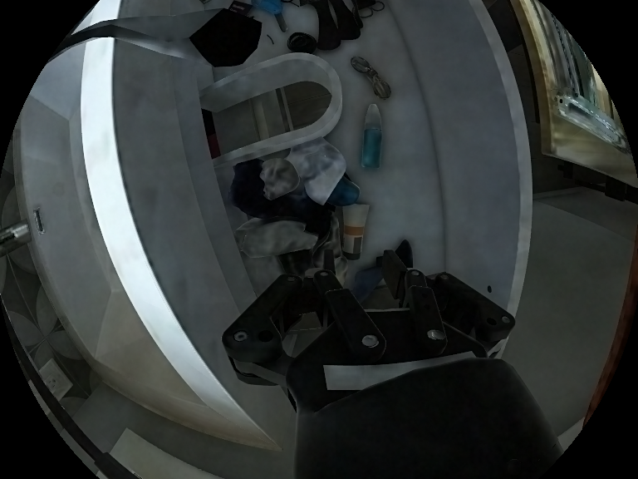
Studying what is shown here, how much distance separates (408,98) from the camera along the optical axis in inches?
10.73

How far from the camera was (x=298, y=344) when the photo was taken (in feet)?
1.240

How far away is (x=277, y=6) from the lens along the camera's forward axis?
223 millimetres

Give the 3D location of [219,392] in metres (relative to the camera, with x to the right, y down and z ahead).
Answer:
(-0.085, 0.130, 0.146)

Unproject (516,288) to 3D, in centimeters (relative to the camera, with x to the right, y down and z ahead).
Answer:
(19.9, 4.9, 16.0)

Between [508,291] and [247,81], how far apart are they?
16.02 inches

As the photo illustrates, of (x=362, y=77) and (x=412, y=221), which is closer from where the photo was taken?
(x=362, y=77)

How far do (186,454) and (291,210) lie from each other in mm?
398

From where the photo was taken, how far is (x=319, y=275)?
12.0cm

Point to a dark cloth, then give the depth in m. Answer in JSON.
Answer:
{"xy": [249, 181], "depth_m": 0.291}

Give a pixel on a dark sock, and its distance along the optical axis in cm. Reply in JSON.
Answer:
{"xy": [307, 209], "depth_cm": 31.1}

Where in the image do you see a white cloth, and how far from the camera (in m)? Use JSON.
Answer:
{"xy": [331, 168], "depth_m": 0.270}

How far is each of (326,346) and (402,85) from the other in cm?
35.4

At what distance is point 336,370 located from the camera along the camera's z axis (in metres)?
0.065

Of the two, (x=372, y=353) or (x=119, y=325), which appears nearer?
(x=372, y=353)

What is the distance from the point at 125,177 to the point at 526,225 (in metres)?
0.305

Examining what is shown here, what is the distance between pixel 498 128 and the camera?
0.444ft

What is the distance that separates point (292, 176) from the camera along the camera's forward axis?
27.2 centimetres

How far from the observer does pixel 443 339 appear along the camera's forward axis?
6.8cm
